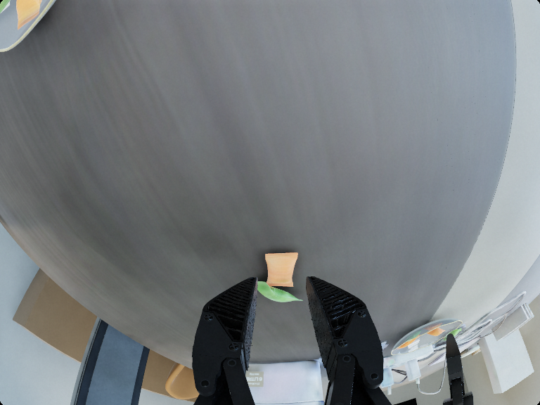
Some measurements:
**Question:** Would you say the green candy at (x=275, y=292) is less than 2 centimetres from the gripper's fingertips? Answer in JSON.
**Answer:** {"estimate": false}

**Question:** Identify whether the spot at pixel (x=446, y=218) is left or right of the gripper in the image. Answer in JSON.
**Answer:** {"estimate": "right"}

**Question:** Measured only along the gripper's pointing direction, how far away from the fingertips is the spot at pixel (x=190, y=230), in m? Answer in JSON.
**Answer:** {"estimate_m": 0.009}

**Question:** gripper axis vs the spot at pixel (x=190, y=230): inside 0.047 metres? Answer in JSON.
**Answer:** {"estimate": false}

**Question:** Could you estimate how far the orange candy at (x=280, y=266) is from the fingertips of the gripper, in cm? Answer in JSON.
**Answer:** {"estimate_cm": 1.2}

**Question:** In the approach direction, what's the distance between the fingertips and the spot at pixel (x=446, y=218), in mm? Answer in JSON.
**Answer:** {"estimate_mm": 5}

